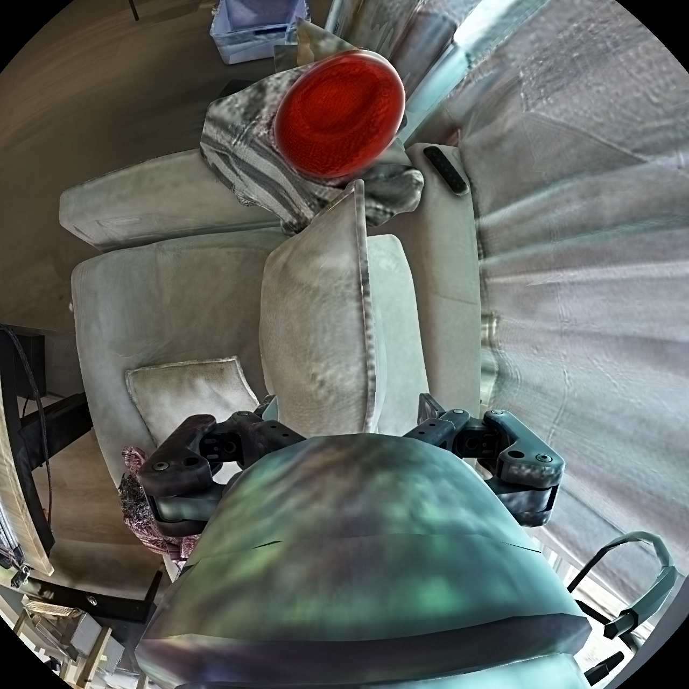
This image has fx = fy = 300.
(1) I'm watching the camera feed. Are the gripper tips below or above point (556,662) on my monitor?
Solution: In the picture, the gripper tips are above point (556,662).
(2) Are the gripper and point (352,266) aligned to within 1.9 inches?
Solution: Nope.
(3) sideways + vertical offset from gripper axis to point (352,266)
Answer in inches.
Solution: The alignment correction needed for point (352,266) in the end effector's frame is 0.1 inches right and 3.7 inches up.
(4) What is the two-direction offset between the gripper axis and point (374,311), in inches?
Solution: In the gripper's own frame, pointing the fingers straight at point (374,311) calls for a shift of 0.8 inches right and 2.3 inches up.
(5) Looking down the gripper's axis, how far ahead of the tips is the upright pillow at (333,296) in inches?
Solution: 2.0 inches.
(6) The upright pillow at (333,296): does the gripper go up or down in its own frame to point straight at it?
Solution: To aim directly at the upright pillow at (333,296), the end effector must shift, in its own frame, up.
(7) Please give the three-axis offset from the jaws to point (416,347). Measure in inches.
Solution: 4.2 inches right, 0.2 inches up and 10.5 inches forward from the fingertips.
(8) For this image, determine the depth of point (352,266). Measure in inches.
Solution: About 8.6 inches from the camera.
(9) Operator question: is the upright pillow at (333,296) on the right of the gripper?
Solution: Nope.
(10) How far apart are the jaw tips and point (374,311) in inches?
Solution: I'd put it at 3.1 inches.
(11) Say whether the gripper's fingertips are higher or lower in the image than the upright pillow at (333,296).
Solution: The gripper's fingertips are lower in the image.
